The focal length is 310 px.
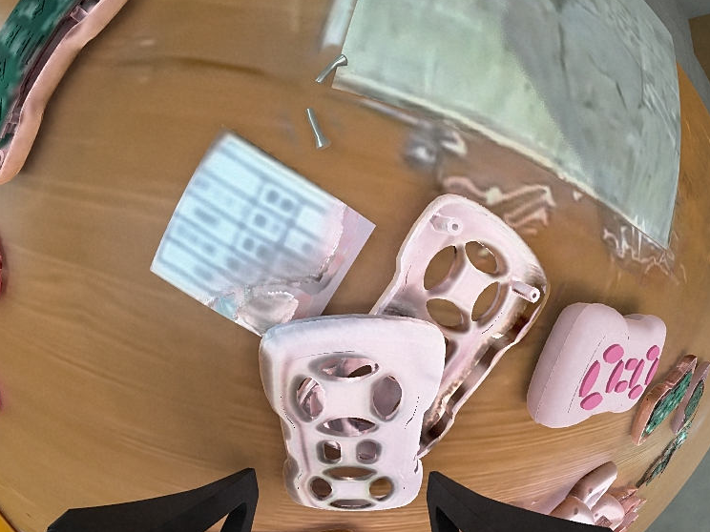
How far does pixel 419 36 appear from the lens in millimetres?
76

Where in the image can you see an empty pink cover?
(418, 371)

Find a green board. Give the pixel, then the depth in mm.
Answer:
(674, 401), 146 mm

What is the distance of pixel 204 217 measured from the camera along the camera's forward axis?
7.8 centimetres

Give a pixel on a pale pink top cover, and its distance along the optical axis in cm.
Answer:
(593, 364), 8.6 cm

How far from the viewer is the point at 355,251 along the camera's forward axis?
87 millimetres

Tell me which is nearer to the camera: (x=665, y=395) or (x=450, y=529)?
(x=450, y=529)

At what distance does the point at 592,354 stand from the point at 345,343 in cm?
8.8

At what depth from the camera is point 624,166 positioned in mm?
98

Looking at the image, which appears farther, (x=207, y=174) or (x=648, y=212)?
(x=648, y=212)

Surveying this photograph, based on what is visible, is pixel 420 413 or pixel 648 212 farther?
pixel 648 212

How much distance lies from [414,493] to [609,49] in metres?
0.199

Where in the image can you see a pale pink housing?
(539, 375)

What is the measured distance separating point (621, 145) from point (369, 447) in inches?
6.34

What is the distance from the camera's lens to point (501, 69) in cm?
8.0

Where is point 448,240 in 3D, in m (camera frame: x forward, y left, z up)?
(0.091, -0.028, 0.008)

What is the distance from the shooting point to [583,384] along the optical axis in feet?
0.284

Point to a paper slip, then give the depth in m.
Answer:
(280,255), 0.084 m

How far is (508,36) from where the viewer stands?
0.248 ft

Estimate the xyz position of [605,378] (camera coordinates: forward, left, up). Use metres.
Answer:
(0.091, -0.100, -0.045)

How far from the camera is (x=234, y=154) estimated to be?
76 millimetres

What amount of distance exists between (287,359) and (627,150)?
0.158 m
